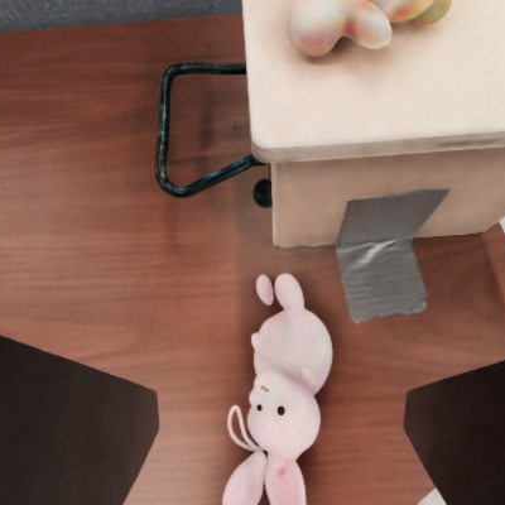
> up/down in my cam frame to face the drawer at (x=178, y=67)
Looks like up.
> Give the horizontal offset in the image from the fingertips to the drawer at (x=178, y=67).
Close to 6.4 cm left.
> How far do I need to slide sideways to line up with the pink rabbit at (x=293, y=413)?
Should be 0.7 cm right.
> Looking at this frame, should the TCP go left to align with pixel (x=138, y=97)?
Yes.
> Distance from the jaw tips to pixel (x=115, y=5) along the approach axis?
23.9 cm.
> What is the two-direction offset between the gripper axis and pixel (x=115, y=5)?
Shift 13.7 cm left and 20.9 cm up.
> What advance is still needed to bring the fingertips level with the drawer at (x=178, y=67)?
That'd be 15.6 cm.
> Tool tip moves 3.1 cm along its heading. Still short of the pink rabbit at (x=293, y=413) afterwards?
Yes.
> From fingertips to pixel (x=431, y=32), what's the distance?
The fingertips are 14.8 cm from pixel (x=431, y=32).
